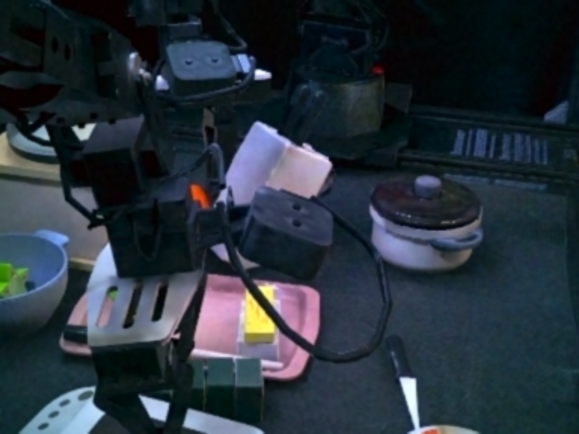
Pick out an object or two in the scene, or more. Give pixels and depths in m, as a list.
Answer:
- blue-grey container (47,253): 0.867 m
- cookware (416,210): 0.912 m
- pot (406,246): 0.919 m
- dark green block (219,371): 0.718 m

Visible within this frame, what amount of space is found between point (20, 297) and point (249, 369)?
21.3cm

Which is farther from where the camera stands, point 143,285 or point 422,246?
point 422,246

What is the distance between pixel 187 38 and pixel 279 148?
0.213 m

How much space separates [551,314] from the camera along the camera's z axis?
87.9cm

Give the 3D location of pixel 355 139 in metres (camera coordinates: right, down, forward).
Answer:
(0.084, -0.099, 1.158)

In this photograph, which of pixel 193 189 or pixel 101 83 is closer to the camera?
pixel 101 83

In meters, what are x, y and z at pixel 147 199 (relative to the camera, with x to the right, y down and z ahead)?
(-0.078, -0.009, 0.493)

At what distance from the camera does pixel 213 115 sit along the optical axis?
2.501ft

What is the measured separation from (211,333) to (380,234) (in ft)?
0.723

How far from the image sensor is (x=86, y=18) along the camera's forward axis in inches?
15.89

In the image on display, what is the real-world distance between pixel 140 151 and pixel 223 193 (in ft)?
1.454

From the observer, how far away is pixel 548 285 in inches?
36.47

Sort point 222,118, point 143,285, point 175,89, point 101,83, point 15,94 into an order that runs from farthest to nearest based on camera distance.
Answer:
1. point 222,118
2. point 175,89
3. point 143,285
4. point 101,83
5. point 15,94

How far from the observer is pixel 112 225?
0.498m

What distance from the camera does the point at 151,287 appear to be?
1.656ft

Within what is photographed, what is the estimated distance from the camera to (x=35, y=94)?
1.205ft

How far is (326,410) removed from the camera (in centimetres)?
74.0
